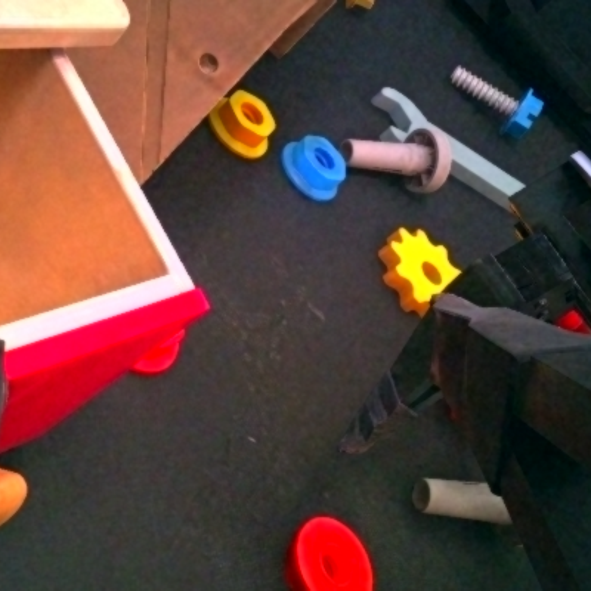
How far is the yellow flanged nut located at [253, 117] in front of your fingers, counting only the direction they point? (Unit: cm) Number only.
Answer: 30.5
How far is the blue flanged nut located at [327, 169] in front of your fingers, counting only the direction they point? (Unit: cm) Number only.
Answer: 29.5
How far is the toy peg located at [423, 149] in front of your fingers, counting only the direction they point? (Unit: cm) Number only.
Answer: 33.8
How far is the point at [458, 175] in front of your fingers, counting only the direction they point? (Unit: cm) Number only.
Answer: 38.1
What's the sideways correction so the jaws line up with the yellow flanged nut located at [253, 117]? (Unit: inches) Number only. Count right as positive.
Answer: 1.4
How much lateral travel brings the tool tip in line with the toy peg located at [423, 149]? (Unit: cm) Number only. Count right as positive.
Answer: 13.0
